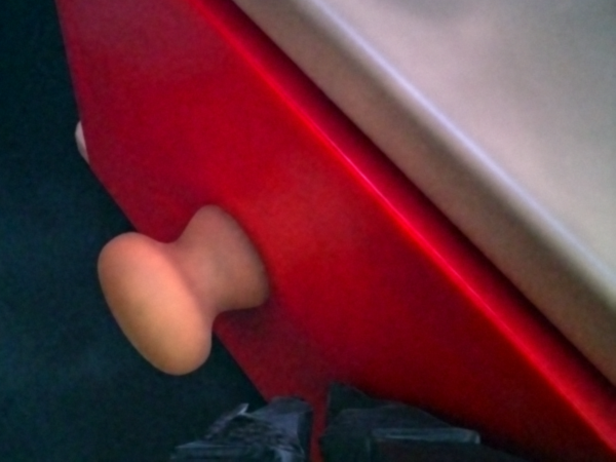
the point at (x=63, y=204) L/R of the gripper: left
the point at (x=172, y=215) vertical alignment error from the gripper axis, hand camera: 0.019 m up
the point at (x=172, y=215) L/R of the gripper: left
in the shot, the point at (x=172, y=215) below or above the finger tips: above
